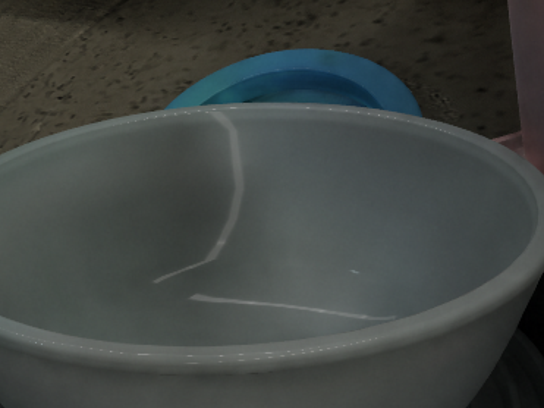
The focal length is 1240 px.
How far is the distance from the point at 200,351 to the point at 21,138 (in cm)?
31.4

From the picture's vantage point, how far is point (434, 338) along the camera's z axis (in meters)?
0.240

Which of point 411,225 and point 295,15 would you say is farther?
point 295,15

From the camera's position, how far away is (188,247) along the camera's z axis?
0.359 m

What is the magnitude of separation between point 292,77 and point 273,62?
1.0cm

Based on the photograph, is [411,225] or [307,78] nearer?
[411,225]

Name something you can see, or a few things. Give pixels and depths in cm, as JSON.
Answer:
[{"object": "light blue bowl", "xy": [159, 267], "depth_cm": 35.5}]

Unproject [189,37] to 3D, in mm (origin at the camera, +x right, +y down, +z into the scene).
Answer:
(-36, -73, 547)

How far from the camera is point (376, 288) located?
0.345m

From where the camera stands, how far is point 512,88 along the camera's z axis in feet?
1.566

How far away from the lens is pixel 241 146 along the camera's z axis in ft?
1.184

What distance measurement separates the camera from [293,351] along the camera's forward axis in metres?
0.228

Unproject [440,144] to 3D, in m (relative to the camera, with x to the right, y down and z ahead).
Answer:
(0.045, -0.016, 0.336)

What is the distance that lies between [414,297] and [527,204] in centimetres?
5.2

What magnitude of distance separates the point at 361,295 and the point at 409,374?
0.338 ft

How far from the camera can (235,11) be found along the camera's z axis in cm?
55.3

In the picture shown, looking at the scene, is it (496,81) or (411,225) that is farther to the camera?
(496,81)

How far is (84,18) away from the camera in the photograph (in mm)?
576
